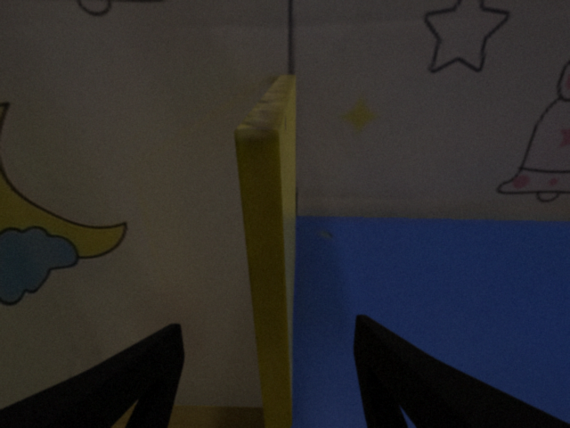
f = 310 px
The distance from the camera to pixel <413, 325> is 19.8 cm.
The distance from the camera to pixel <336, 351> is 18.1 cm.
The distance from the camera to pixel <331, 409> is 15.2 cm.
The distance from the camera to pixel <539, 285> is 23.2 cm.
The distance from the camera to pixel <447, 308> is 21.1 cm.
